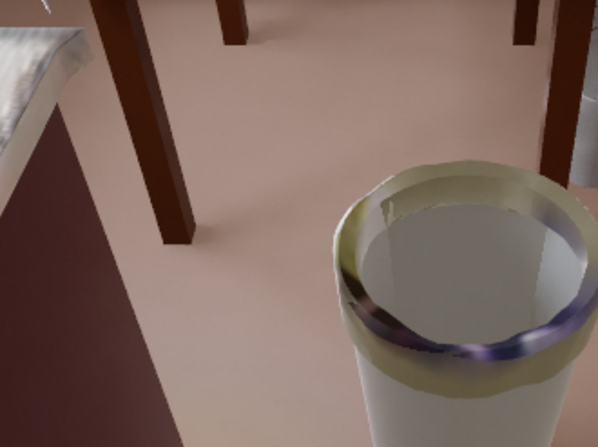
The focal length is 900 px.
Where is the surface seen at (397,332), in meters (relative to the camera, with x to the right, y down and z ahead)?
(0.095, 0.104, 0.852)

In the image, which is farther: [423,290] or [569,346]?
[423,290]

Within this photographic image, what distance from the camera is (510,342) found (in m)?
0.832

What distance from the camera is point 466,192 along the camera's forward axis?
40.58 inches

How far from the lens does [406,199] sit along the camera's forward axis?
1022 millimetres

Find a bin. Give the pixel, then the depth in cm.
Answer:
(477, 308), 116.7 cm

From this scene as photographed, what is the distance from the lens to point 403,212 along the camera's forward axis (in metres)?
1.030

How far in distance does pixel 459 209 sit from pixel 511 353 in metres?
0.279

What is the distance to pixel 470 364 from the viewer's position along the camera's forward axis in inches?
32.81

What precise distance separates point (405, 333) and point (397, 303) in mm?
283

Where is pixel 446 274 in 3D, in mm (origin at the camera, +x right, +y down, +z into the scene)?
(189, 64, 1134)

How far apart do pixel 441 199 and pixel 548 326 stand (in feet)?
0.801

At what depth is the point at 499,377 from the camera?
2.774 feet

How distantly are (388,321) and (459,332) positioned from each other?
1.197 ft

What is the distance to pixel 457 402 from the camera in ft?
2.945

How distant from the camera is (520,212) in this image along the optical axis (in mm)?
1016
